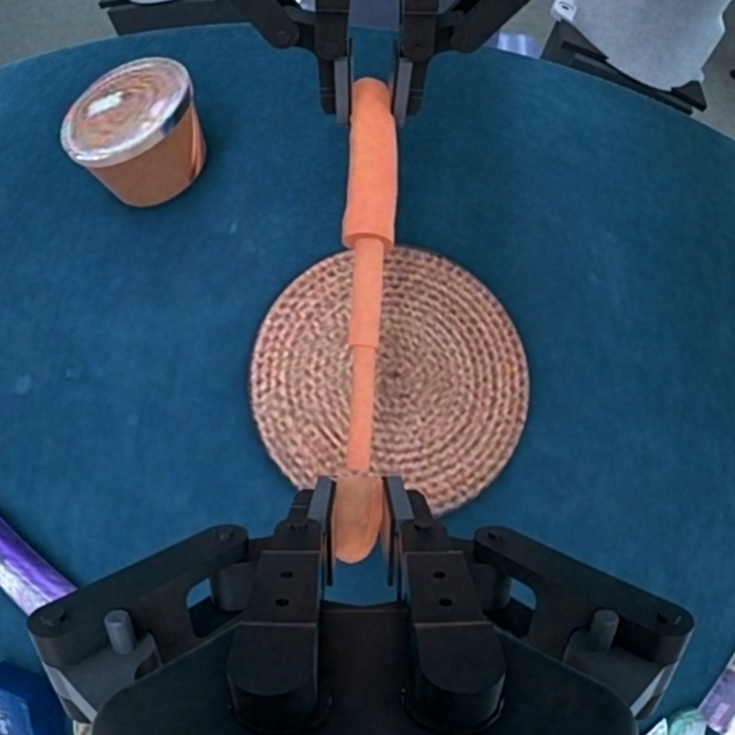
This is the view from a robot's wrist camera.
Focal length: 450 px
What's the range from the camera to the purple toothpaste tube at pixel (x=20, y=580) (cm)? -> 20.0 cm.
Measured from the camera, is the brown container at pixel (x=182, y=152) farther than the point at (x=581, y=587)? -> Yes.
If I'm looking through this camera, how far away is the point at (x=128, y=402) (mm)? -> 250 mm.
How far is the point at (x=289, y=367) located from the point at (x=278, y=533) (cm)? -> 15.5 cm.
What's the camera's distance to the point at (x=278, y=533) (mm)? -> 104 mm.
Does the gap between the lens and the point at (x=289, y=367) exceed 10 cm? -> Yes.
